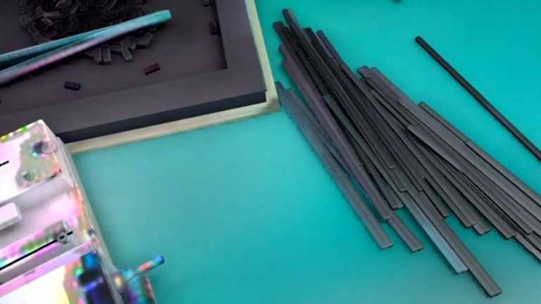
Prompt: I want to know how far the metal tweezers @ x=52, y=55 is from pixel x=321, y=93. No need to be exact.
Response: About 15 centimetres apart.

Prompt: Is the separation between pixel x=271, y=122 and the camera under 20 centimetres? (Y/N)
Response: N

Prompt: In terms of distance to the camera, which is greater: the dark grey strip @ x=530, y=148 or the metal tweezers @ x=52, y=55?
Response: It would be the metal tweezers.

